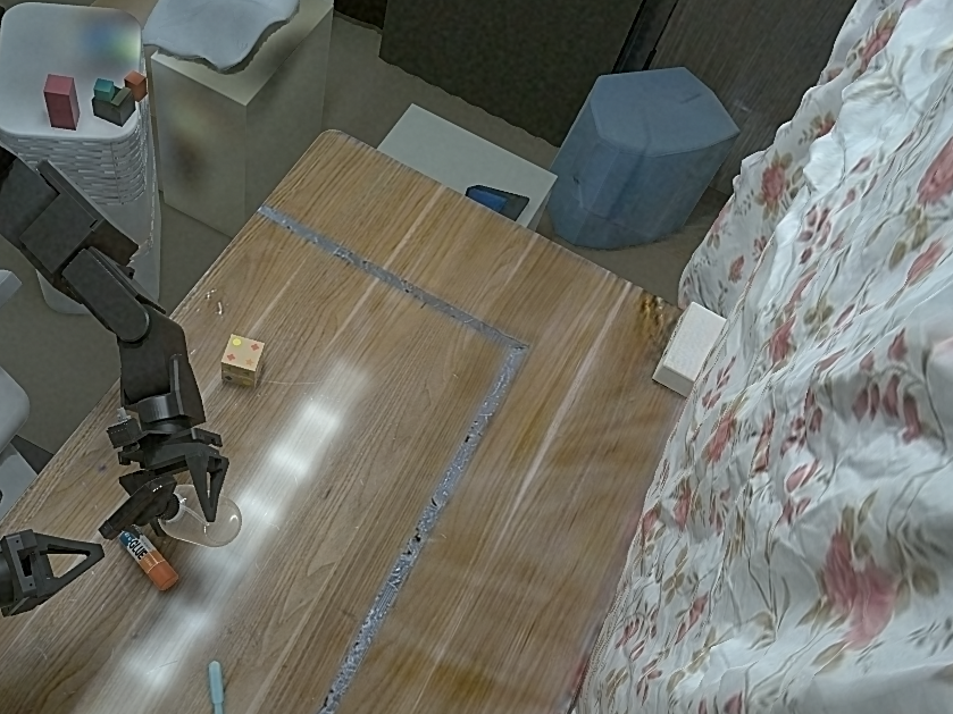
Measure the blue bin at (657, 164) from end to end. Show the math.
Real size ≈ 52.6 cm
Edges: (581, 246), (690, 72)
Size in the image = √((690 − 581)² + (246 − 72)²) = 205 px
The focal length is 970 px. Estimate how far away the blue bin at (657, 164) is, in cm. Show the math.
Depth = focal length × real size ÷ size in the image = 970 × 52.6 ÷ 205 = 248.9 cm
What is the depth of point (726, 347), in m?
1.096
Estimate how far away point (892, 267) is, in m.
0.780
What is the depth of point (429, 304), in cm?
147.7
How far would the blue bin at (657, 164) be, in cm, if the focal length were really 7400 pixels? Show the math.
Depth = focal length × real size ÷ size in the image = 7400 × 52.6 ÷ 205 = 1898.7 cm
